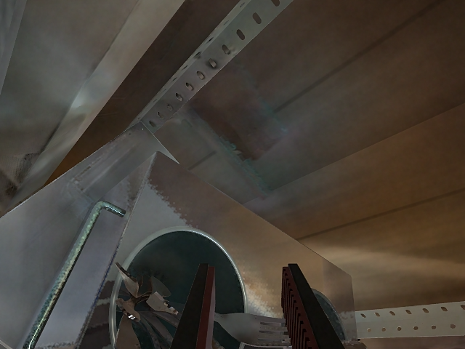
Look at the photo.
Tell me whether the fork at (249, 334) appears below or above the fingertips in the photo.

Below.

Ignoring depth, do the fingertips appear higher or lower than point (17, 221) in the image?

Lower.

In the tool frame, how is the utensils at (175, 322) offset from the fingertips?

54 millimeters to the left, 81 millimeters down, 79 millimeters forward.

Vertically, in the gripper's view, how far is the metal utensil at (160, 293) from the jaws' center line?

67 millimeters down.

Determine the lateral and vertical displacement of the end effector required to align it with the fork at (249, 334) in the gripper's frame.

6 millimeters to the right, 89 millimeters down.

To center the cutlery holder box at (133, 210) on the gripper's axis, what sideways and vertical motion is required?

81 millimeters to the left, 14 millimeters up.

